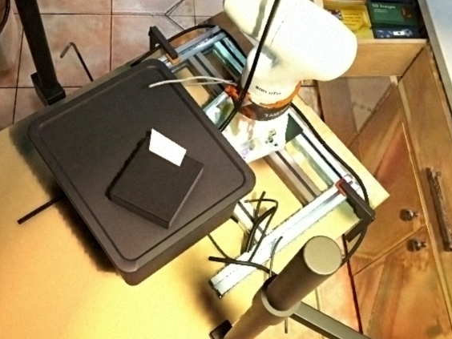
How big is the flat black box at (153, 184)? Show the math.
True size ≈ 14.1 cm
Opposite edges: (136, 214), (178, 145)
Size in the image = sqrt((178 - 136)^2 + (214 - 145)^2) = 81 px
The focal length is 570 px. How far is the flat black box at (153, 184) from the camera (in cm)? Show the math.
Depth = focal length * true size / size in the image = 570 * 14.1 / 81 = 99.2 cm
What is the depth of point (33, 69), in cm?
220.3
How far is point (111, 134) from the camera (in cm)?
106.2
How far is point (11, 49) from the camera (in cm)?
215.0
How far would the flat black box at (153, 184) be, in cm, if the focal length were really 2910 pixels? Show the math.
Depth = focal length * true size / size in the image = 2910 * 14.1 / 81 = 506.6 cm
